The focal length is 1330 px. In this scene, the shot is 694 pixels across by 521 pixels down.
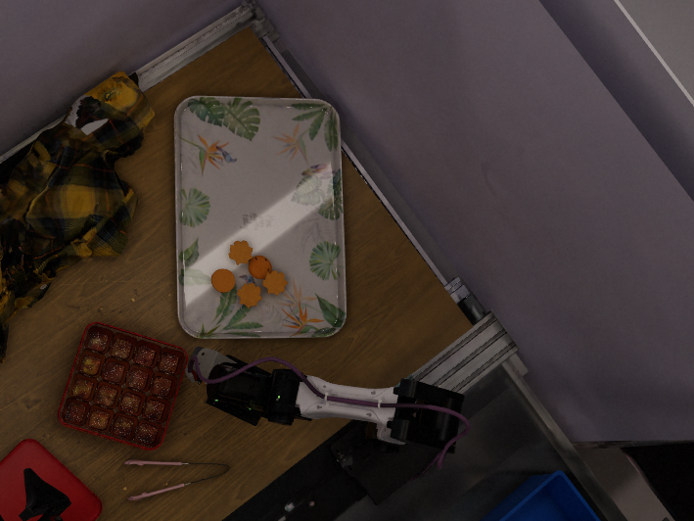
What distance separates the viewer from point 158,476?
2.327 metres

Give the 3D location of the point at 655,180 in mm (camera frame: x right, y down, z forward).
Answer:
(385, -100, 1654)

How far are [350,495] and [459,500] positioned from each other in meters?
0.205

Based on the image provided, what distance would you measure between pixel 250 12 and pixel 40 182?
545 millimetres

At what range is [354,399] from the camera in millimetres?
2029

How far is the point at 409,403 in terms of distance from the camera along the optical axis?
6.471 ft

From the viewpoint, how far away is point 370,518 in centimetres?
239.5

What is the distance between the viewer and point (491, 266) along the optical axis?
2.361m

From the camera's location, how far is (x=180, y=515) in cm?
232.5

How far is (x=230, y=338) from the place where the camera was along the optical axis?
2.370 meters

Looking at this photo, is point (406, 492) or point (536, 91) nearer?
point (536, 91)

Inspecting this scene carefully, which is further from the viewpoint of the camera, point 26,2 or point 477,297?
point 477,297

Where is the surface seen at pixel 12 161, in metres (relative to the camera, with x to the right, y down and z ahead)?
(-0.589, -0.175, 2.342)

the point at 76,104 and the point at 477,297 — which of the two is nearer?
the point at 76,104

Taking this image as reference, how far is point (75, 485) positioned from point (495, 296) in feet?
2.699

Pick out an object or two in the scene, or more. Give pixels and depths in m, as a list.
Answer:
- white tray (266, 166): 2.448 m

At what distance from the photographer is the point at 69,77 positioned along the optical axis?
7.154 ft

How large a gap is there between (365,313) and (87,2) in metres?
0.855
